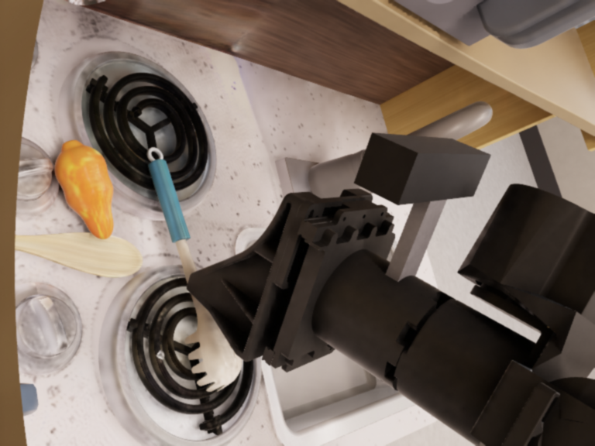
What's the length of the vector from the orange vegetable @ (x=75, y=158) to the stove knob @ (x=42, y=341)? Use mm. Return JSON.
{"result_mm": 112}
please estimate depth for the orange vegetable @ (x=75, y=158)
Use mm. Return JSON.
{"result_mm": 382}
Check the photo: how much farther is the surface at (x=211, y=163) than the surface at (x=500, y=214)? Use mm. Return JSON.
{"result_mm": 196}
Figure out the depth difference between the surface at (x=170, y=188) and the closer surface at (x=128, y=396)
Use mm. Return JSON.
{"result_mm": 59}
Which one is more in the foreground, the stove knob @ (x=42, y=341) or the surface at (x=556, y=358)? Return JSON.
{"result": "surface at (x=556, y=358)"}
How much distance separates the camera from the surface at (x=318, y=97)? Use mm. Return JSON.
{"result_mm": 687}
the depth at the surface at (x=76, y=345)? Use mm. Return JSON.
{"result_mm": 368}
